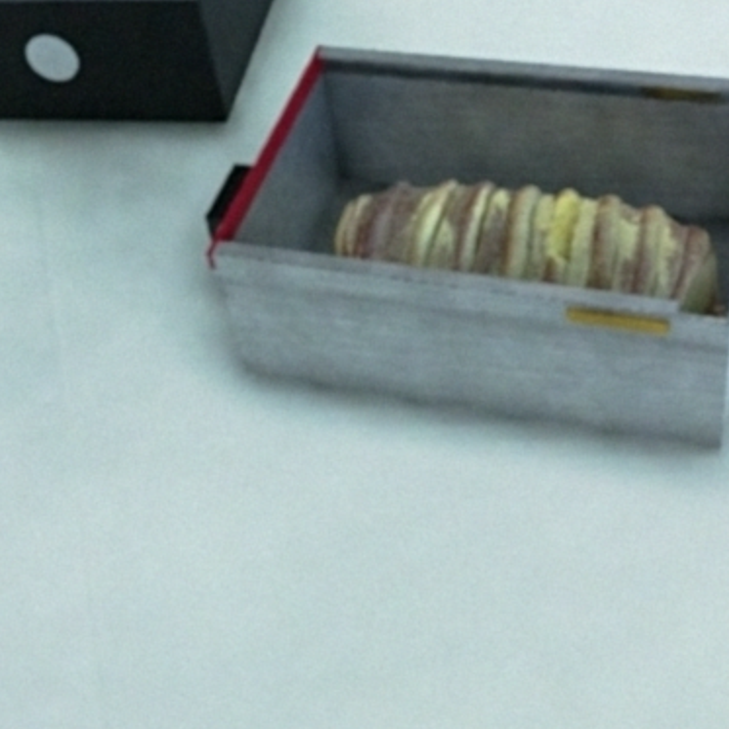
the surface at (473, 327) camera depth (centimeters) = 54
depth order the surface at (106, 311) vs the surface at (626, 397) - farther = surface at (106, 311)
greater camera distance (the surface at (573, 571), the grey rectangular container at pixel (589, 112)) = grey rectangular container at pixel (589, 112)
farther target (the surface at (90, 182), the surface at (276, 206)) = surface at (90, 182)
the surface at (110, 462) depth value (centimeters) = 58
